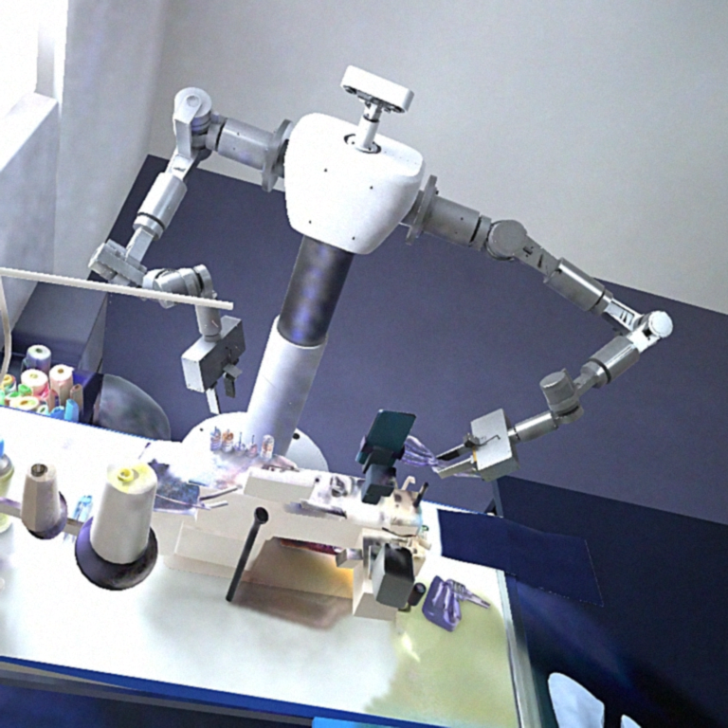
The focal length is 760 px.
Which one is less deep in the scene, the navy fabric @ 471,539 or the dark teal phone @ 398,423?
dark teal phone
How much more distant than the white thread cone @ 124,495 is the white sewing machine @ 228,495? (in feet) Number only.
1.2
Tell me the distance from the viewpoint to the thread stand @ 87,555. (in feet) Number only.
4.0
Tell me the distance from the camera to point 166,516. (in feet) Number only.
4.6
From the camera's point of view, which is nearer: point 94,346 or point 426,456?
point 426,456
